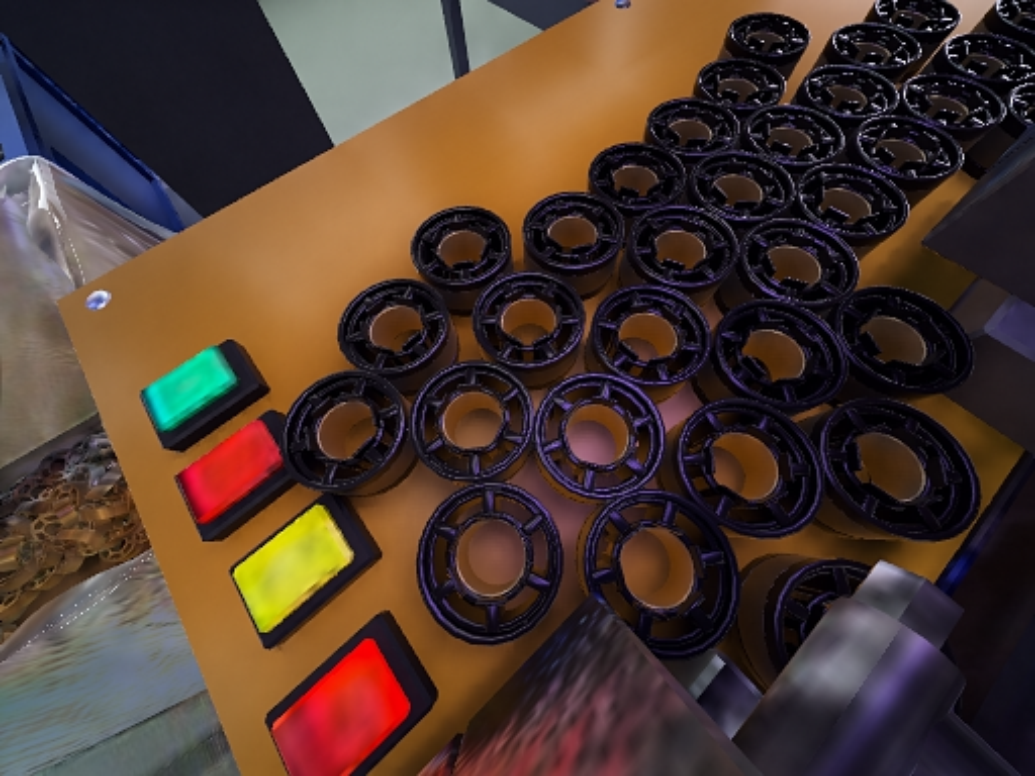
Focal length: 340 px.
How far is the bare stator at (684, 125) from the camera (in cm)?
10.4
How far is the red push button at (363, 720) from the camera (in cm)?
5.9
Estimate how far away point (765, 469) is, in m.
0.068
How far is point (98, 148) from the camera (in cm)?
36.0
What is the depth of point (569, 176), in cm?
11.4
